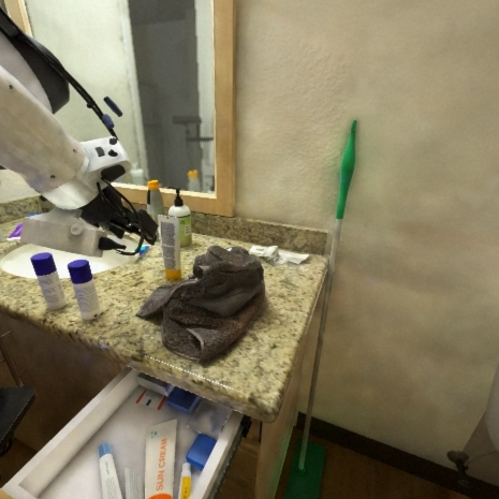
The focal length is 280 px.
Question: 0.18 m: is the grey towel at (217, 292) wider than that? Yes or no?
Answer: yes

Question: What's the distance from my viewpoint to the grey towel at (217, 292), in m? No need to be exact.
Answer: 0.53 m

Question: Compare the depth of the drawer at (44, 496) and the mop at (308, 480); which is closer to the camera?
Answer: the drawer

